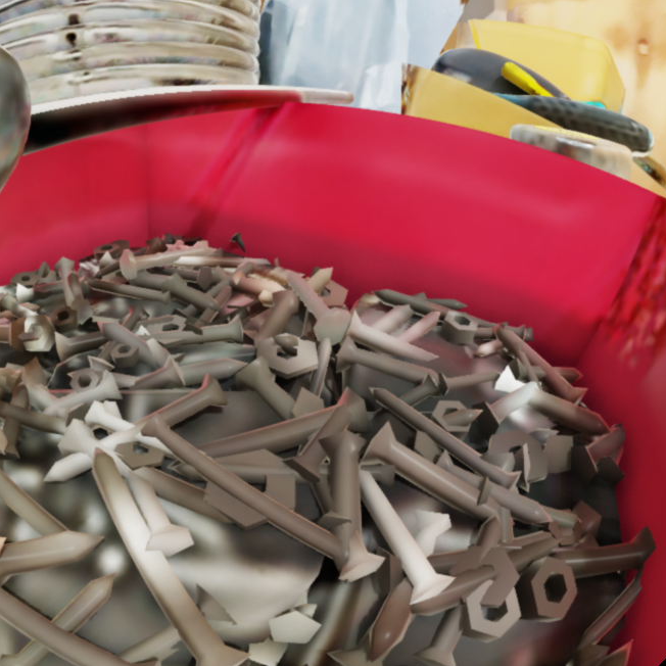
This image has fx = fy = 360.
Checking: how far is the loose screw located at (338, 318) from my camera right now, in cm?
6.1

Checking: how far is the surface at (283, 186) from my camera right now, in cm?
8.2

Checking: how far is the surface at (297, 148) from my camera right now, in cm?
7.7

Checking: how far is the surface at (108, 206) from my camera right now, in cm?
8.5

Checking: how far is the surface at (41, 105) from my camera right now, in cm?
2.4

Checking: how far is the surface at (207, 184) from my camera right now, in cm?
9.0

